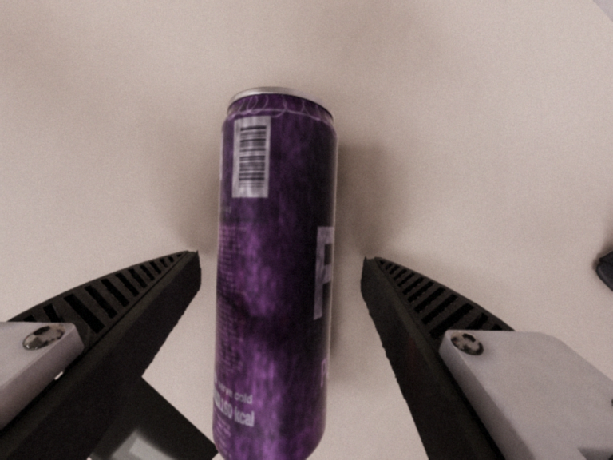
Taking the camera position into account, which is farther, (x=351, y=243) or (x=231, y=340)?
(x=351, y=243)

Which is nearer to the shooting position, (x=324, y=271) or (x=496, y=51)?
(x=324, y=271)

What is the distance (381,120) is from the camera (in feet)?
0.469

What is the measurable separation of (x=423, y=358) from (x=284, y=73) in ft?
0.530

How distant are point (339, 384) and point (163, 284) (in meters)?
0.125

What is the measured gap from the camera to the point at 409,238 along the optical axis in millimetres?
146

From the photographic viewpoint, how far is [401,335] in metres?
0.076

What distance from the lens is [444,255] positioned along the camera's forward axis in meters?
0.146

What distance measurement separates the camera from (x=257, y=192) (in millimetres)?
86

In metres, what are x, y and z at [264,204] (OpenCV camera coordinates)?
(-0.016, -0.010, 0.086)

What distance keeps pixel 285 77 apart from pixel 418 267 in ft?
0.486

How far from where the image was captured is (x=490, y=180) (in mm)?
146

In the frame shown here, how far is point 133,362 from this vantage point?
0.072 metres

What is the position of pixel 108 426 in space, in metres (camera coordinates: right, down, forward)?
(-0.055, 0.055, 0.063)

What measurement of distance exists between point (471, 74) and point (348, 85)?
0.260 ft

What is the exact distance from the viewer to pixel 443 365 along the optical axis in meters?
0.061
